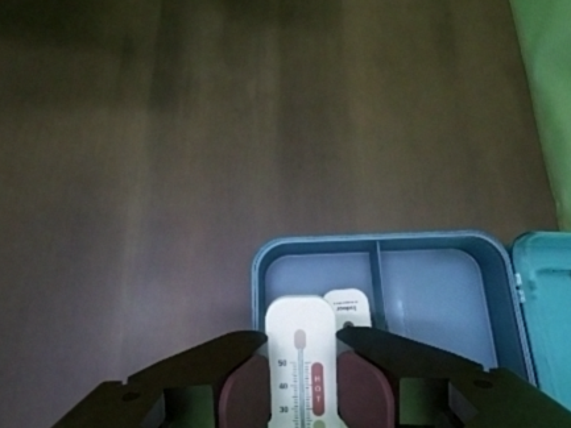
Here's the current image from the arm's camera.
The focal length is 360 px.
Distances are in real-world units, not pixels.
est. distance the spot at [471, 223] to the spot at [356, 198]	118 mm
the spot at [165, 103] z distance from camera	415 mm
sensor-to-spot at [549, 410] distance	85 mm
